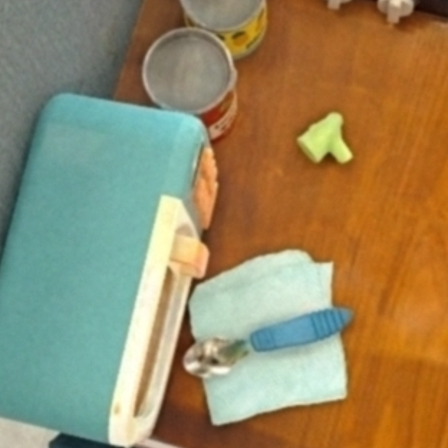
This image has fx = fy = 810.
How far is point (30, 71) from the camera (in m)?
0.506
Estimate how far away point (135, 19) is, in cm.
70.7
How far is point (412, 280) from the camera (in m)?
0.634
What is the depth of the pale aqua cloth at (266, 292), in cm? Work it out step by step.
Actual size ≈ 11.9 cm
Edges: (191, 320), (332, 268)
Size in the image = √((332 - 191)² + (320 - 268)²) = 150 px
Distance from the camera = focal length · actual size / size in the image = 810 · 11.9 / 150 = 64.3 cm
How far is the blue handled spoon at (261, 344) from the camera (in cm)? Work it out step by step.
Actual size ≈ 12.9 cm
Edges: (184, 363), (347, 324)
Size in the image = √((347 - 184)² + (363 - 324)²) = 168 px
Distance from the camera = focal length · actual size / size in the image = 810 · 12.9 / 168 = 62.2 cm
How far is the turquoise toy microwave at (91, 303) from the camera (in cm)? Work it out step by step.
Actual size ≈ 21.1 cm
Edges: (58, 432), (143, 106)
Size in the image = √((143 - 58)² + (432 - 106)²) = 337 px
Distance from the camera = focal length · actual size / size in the image = 810 · 21.1 / 337 = 50.7 cm
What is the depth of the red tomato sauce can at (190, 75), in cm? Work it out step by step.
Actual size ≈ 7.9 cm
Edges: (149, 49), (236, 105)
Size in the image = √((236 - 149)² + (105 - 49)²) = 103 px
Distance from the camera = focal length · actual size / size in the image = 810 · 7.9 / 103 = 62.1 cm
